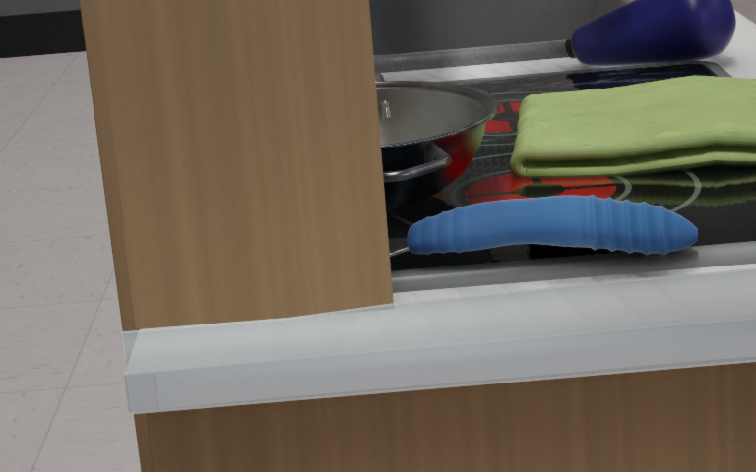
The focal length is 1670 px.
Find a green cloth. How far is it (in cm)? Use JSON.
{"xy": [602, 133], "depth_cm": 59.8}
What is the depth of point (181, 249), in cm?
47.3
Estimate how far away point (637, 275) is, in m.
0.49
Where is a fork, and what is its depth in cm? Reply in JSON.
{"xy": [498, 228], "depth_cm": 48.6}
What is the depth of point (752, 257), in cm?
49.2
